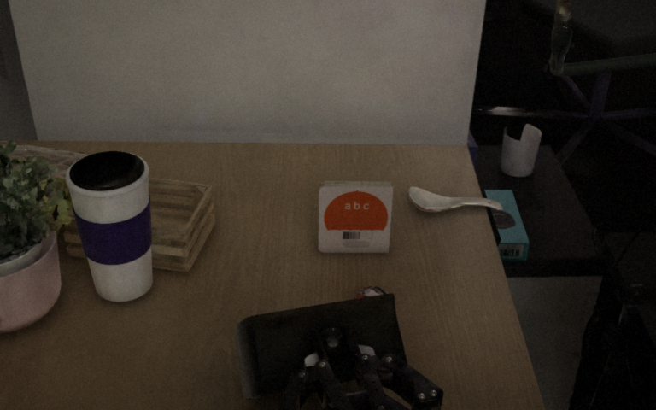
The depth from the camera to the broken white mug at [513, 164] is 1.623 metres.
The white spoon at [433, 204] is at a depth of 1.158 metres.
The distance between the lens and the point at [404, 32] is 1.277 metres.
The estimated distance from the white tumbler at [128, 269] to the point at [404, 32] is 0.579 metres.
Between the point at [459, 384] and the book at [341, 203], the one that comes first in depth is the point at [459, 384].
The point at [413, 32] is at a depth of 1.276 metres.
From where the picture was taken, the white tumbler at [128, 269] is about 0.955 metres away.
